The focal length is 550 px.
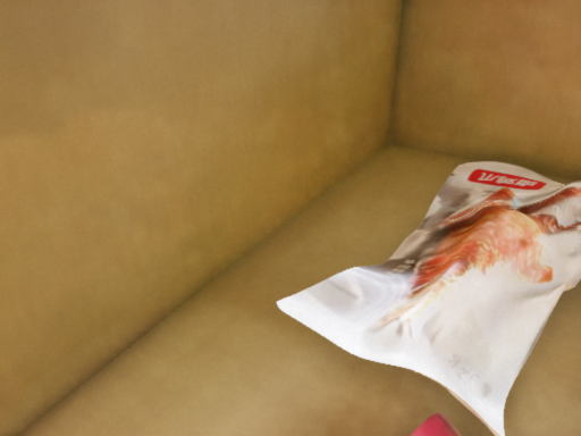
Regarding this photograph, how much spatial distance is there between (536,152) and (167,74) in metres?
0.178

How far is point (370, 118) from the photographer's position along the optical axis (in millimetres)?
269

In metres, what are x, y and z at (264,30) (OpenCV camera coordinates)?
(-0.009, -0.063, 0.185)

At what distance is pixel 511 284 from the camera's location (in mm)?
171

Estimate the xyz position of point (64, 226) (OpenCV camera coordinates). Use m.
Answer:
(-0.057, 0.002, 0.138)

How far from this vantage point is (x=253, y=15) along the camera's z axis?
17.8cm

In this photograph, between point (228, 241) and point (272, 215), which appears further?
point (272, 215)

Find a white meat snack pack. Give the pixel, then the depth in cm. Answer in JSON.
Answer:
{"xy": [488, 270], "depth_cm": 16.5}

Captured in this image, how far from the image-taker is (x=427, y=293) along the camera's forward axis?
149 millimetres

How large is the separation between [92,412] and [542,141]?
0.215 metres

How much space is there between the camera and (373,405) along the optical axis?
0.146 meters

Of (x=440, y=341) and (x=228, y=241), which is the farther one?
(x=228, y=241)

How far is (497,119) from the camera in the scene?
258mm

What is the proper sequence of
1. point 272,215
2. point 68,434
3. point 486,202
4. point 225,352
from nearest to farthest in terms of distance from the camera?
point 68,434
point 225,352
point 486,202
point 272,215

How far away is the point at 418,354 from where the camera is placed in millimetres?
133

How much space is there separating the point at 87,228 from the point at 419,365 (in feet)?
0.296

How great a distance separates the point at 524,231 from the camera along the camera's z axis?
6.94 inches

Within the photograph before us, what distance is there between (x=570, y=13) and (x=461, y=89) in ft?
0.178
